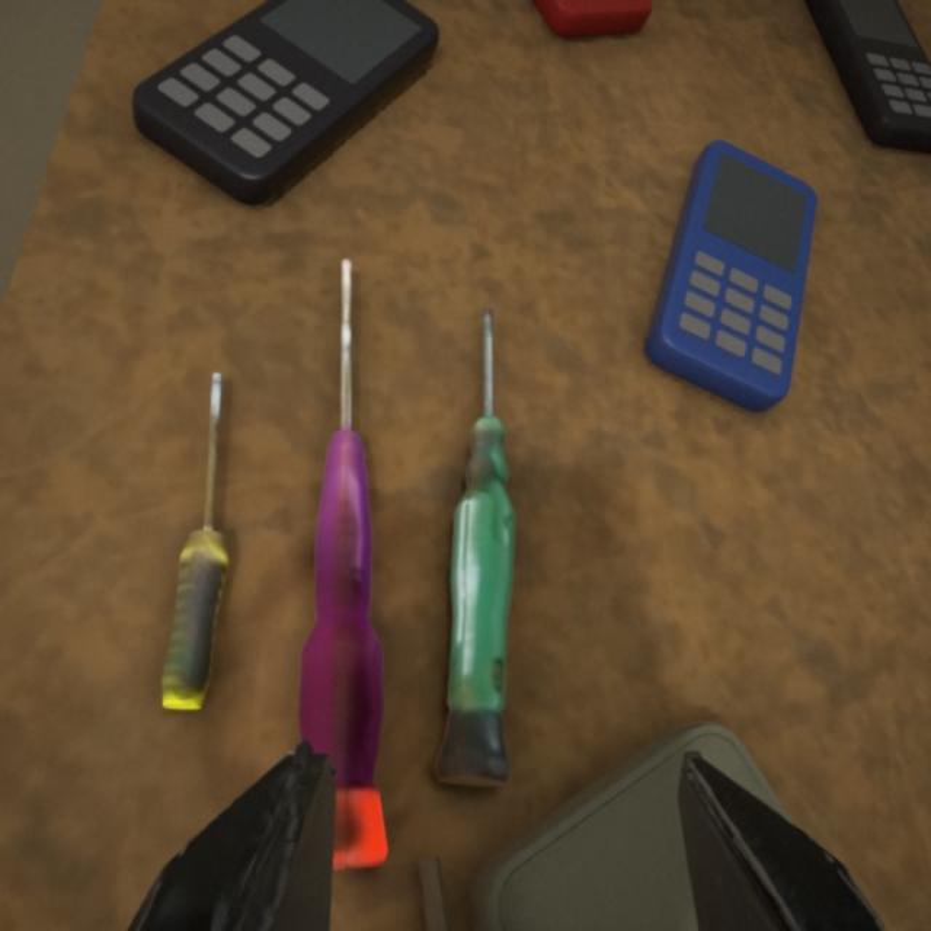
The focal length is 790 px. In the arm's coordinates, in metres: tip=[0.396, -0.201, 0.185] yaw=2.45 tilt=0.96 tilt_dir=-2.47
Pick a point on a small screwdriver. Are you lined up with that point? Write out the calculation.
Small screwdriver: at (188, 642)
Where the gripper would land, going straight down: (367, 802)
Gap right in the image ≈ -0.041 m
Gap up in the image ≈ 0.032 m
Image right, in the arm's axes = (cos(yaw), sin(yaw)) = (cos(2.45), sin(2.45)) = (-0.770, 0.638)
Image up, in the arm's axes = (-sin(yaw), cos(yaw)) = (-0.638, -0.770)
Move = gap right × image right + gap up × image up = -0.041 × (-0.770, 0.638) + 0.032 × (-0.638, -0.770) = (0.011, -0.051) m
New position = tip + move = (0.396, -0.201) + (0.011, -0.051) = (0.407, -0.252) m
Distance to move = √(0.011² + (-0.051)²) = 0.052 m
Lined up (within 0.02 m)? 0.052 ≥ 0.02, so no
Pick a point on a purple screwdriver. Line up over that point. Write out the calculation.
Purple screwdriver: at (325, 688)
Where the gripper would land, going straight down: (367, 802)
Gap right in the image ≈ -0.011 m
Gap up in the image ≈ 0.022 m
Image right, in the arm's axes = (cos(yaw), sin(yaw)) = (cos(2.45), sin(2.45)) = (-0.770, 0.638)
Image up, in the arm's axes = (-sin(yaw), cos(yaw)) = (-0.638, -0.770)
Move = gap right × image right + gap up × image up = -0.011 × (-0.770, 0.638) + 0.022 × (-0.638, -0.770) = (-0.006, -0.024) m
New position = tip + move = (0.396, -0.201) + (-0.006, -0.024) = (0.390, -0.225) m
Distance to move = √((-0.006)² + (-0.024)²) = 0.025 m
Already lined up (within 0.02 m)? 0.025 ≥ 0.02, so no
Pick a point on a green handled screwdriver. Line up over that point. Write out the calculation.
Green handled screwdriver: at (472, 640)
Where the gripper would land, going straight down: (367, 802)
Gap right in the image ≈ 0.023 m
Gap up in the image ≈ 0.036 m
Image right, in the arm's axes = (cos(yaw), sin(yaw)) = (cos(2.45), sin(2.45)) = (-0.770, 0.638)
Image up, in the arm's axes = (-sin(yaw), cos(yaw)) = (-0.638, -0.770)
Move = gap right × image right + gap up × image up = 0.023 × (-0.770, 0.638) + 0.036 × (-0.638, -0.770) = (-0.041, -0.013) m
New position = tip + move = (0.396, -0.201) + (-0.041, -0.013) = (0.355, -0.214) m
Distance to move = √((-0.041)² + (-0.013)²) = 0.043 m
Already lined up (within 0.02 m)? 0.043 ≥ 0.02, so no
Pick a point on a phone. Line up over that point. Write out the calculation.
Phone: at (271, 127)
Where the gripper would land, going straight down: (367, 802)
Gap right in the image ≈ -0.041 m
Gap up in the image ≈ 0.191 m
Image right, in the arm's axes = (cos(yaw), sin(yaw)) = (cos(2.45), sin(2.45)) = (-0.770, 0.638)
Image up, in the arm's axes = (-sin(yaw), cos(yaw)) = (-0.638, -0.770)
Move = gap right × image right + gap up × image up = -0.041 × (-0.770, 0.638) + 0.191 × (-0.638, -0.770) = (-0.090, -0.173) m
New position = tip + move = (0.396, -0.201) + (-0.090, -0.173) = (0.306, -0.374) m
Distance to move = √((-0.090)² + (-0.173)²) = 0.195 m
Already lined up (within 0.02 m)? 0.195 ≥ 0.02, so no
